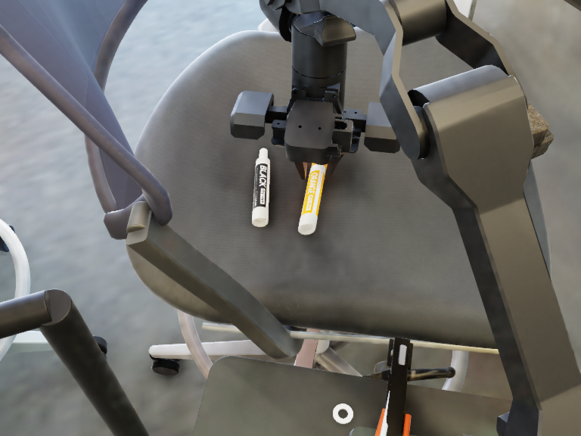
- the orange marker at (315, 175) distance from the point at (171, 132) (centimeters): 22.1
- shallower of the orange marker at (315, 175) and the point at (484, 267): point at (484, 267)
- the point at (171, 132) vs the point at (12, 431) nearer camera: point at (171, 132)
- camera range to the point at (293, 428) (centimeters): 66.9
- the point at (113, 300) / the point at (12, 431) distance (centimeters): 34.8
- camera-to-point at (164, 375) distance (centimeters): 147.4
- depth reading for the point at (113, 300) (centimeters): 158.8
